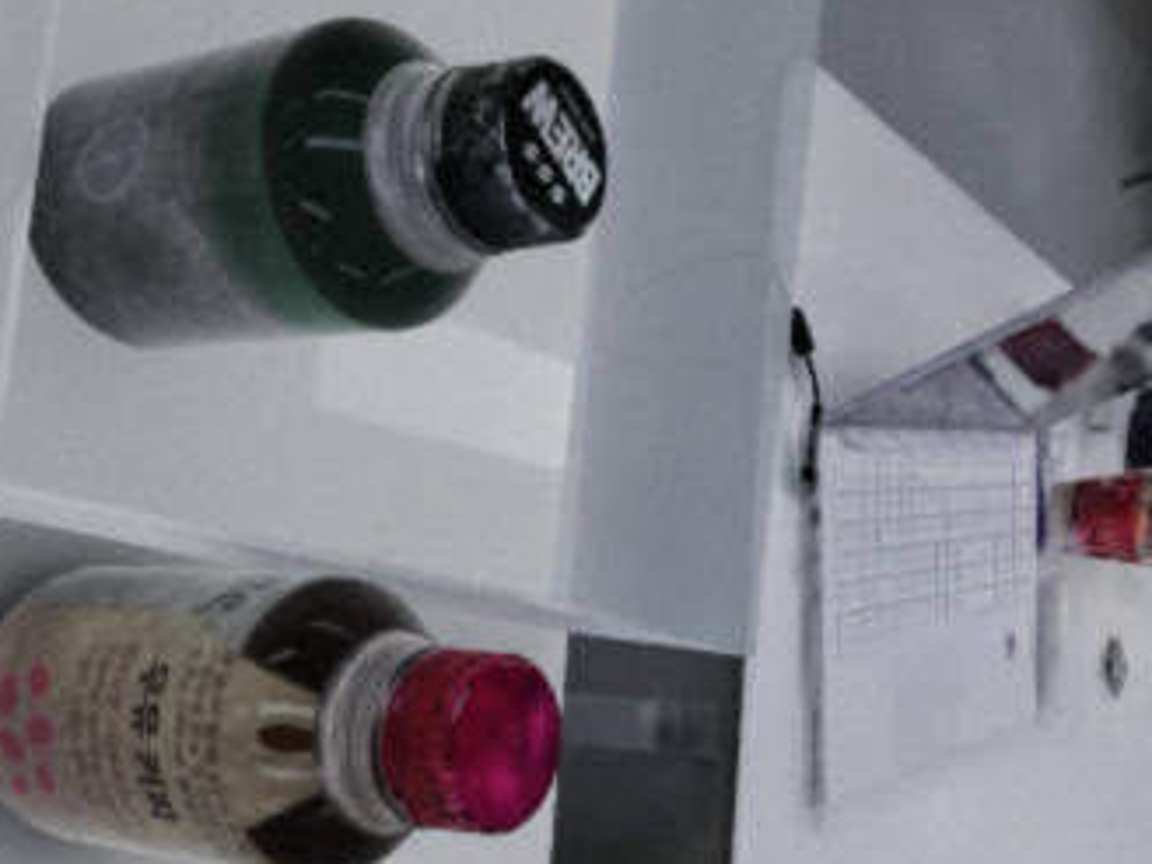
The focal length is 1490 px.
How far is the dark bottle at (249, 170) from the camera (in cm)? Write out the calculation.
Physical span ~ 6.2 cm
Edge pixels: (224, 46), (285, 342)
Span in the image = sqrt((285 - 224)**2 + (342 - 46)**2) = 302 px
Distance from the camera = focal length * physical span / span in the image = 1490 * 6.2 / 302 = 30.6 cm
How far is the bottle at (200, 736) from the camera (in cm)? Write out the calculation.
Physical span ~ 6.2 cm
Edge pixels: (186, 860), (219, 570)
Span in the image = sqrt((219 - 186)**2 + (860 - 570)**2) = 292 px
Distance from the camera = focal length * physical span / span in the image = 1490 * 6.2 / 292 = 31.6 cm
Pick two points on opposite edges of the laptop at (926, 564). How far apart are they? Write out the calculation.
Physical span ~ 32.6 cm
Edge pixels: (812, 737), (1127, 262)
Span in the image = sqrt((1127 - 812)**2 + (737 - 262)**2) = 570 px
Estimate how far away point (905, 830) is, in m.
1.030
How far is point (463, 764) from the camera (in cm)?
28.3
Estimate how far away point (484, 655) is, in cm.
29.4
